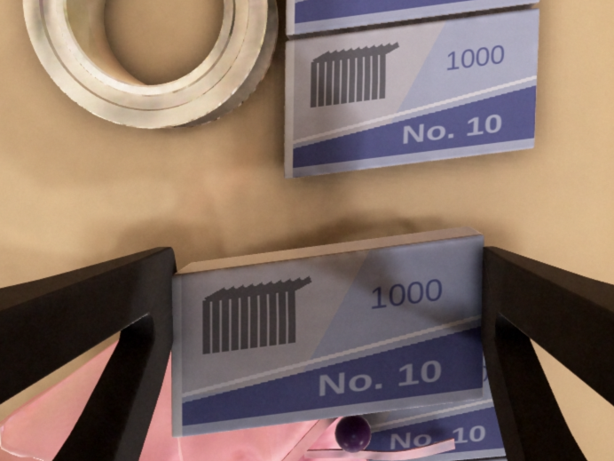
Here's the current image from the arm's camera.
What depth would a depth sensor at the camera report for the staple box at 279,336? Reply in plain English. That's 10.9 cm.
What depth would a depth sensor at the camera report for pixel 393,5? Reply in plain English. That's 12.4 cm.
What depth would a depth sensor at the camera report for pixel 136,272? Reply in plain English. That's 9.1 cm.
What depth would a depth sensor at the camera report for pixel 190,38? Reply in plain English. That's 14.2 cm.
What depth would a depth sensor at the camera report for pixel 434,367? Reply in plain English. That's 10.7 cm.
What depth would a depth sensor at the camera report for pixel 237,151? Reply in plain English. That's 14.7 cm.
